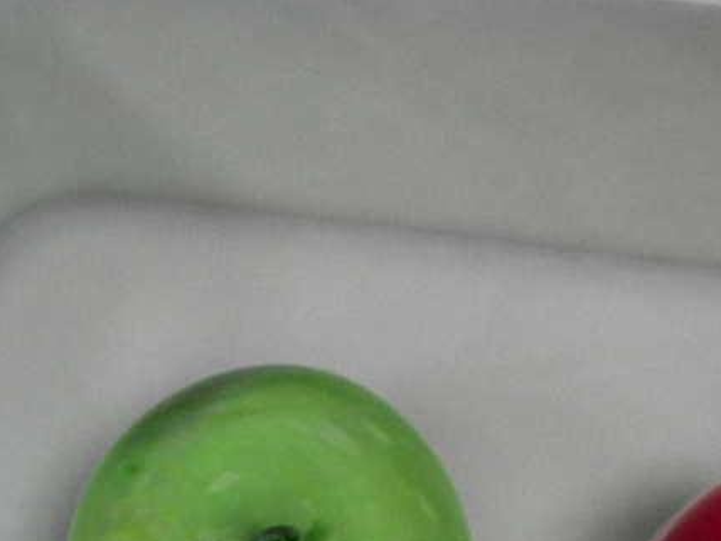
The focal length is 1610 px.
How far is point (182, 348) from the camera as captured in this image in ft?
1.281

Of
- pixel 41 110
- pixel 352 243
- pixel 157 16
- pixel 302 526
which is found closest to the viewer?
pixel 302 526

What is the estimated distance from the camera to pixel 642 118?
354 millimetres

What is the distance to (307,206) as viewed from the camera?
1.306 ft

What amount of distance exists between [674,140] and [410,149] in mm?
61

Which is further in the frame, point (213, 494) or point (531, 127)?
point (531, 127)

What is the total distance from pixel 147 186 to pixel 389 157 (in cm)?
6.4

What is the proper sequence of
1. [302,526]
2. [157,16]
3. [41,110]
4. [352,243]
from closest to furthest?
[302,526]
[157,16]
[41,110]
[352,243]

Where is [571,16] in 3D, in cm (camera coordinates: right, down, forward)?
(4.4, -5.3, 33.2)

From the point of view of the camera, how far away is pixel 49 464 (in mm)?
378

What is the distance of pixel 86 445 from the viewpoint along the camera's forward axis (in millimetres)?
380

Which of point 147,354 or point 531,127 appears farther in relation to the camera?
point 147,354

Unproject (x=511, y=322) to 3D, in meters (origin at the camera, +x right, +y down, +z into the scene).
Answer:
(0.037, 0.013, 0.393)

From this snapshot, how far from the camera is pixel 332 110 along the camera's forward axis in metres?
0.366

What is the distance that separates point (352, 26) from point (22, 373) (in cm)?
11.9

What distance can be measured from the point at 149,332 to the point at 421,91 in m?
0.092

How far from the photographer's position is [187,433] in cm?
30.8

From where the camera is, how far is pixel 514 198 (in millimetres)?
384

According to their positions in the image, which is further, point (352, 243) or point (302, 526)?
point (352, 243)

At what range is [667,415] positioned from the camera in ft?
1.253

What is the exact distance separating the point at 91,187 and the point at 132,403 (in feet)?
0.187

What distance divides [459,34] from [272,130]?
0.057m

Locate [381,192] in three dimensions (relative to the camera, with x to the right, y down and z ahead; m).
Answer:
(0.005, -0.019, 0.389)
